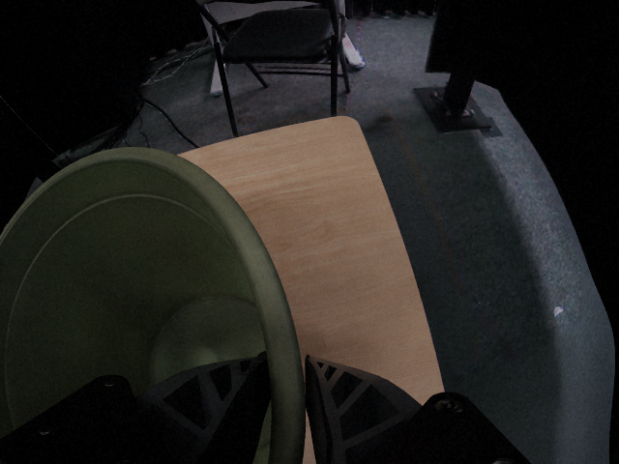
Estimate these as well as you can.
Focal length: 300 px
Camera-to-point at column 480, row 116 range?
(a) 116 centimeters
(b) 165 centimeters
(a) 116 centimeters
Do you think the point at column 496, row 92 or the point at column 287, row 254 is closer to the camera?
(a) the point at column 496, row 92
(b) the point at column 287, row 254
(b) the point at column 287, row 254
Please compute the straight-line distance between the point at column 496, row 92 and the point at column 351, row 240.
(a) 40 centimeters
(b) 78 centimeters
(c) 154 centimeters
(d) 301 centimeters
(c) 154 centimeters
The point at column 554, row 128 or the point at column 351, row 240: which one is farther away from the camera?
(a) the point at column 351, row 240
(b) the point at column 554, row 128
(b) the point at column 554, row 128
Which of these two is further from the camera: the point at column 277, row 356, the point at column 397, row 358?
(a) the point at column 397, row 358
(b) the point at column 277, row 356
(a) the point at column 397, row 358
